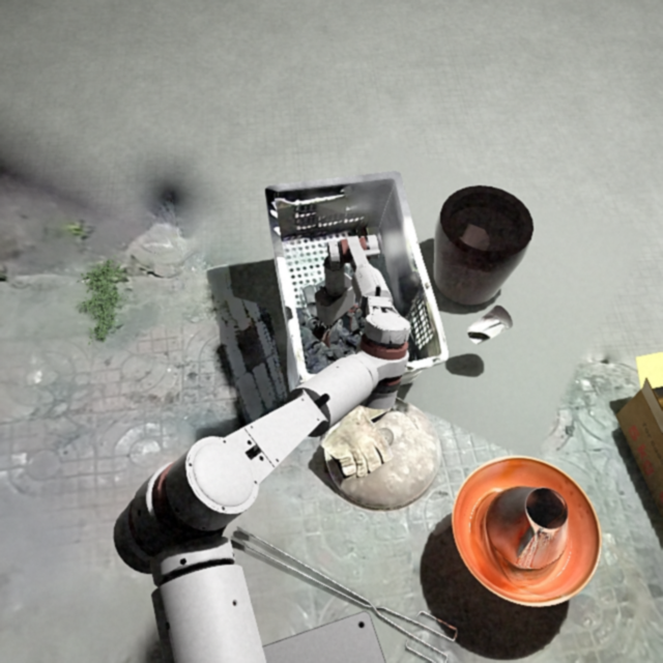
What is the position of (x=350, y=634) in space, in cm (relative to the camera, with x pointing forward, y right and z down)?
(120.1, 3.3, 52.5)

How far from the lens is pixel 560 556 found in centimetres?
152.1

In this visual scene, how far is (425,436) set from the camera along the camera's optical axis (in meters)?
1.747

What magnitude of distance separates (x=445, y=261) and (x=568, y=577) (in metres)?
0.839

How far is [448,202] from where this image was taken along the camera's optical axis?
187.2 centimetres

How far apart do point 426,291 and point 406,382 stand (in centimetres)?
31.6

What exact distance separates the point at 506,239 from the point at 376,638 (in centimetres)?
111.7

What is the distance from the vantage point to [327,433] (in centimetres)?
169.4

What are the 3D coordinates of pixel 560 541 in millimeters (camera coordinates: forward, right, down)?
(1416, 469, 429)

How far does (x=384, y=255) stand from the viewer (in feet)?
6.538

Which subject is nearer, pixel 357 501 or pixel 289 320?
pixel 289 320

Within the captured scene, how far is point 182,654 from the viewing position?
638 mm

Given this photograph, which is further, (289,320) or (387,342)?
(289,320)

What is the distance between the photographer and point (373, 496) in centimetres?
167.8

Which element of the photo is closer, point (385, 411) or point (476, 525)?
point (476, 525)

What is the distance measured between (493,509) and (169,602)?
983 mm

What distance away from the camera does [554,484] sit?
5.217 feet

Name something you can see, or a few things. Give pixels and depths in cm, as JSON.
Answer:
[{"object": "orange hot pot", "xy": [505, 544], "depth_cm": 144.9}]
